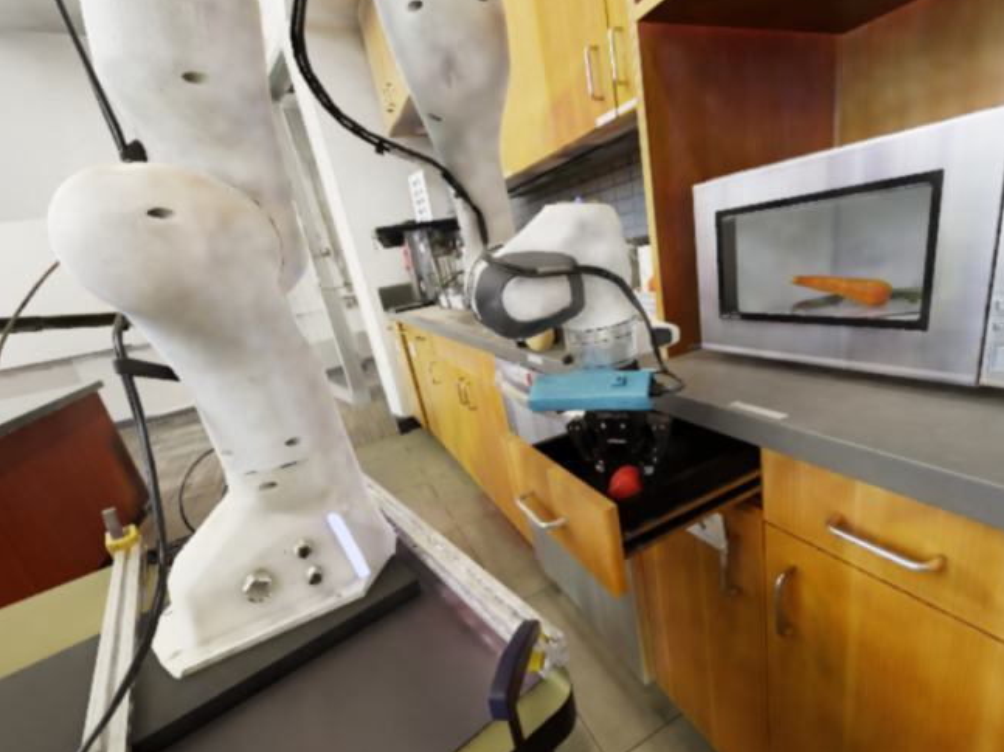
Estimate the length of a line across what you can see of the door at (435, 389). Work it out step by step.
Actual span ≈ 56.9 cm
Edges: (425, 350), (453, 455)
Apparent span = √((453 - 425)² + (455 - 350)²) = 109 px
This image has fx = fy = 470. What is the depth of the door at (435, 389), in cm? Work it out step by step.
Depth = focal length · actual span / apparent span = 470 · 56.9 / 109 = 245.3 cm
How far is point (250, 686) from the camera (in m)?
0.379
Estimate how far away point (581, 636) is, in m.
1.379
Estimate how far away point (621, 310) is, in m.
0.508
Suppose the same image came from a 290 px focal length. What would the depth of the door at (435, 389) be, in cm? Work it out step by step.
Depth = focal length · actual span / apparent span = 290 · 56.9 / 109 = 151.4 cm
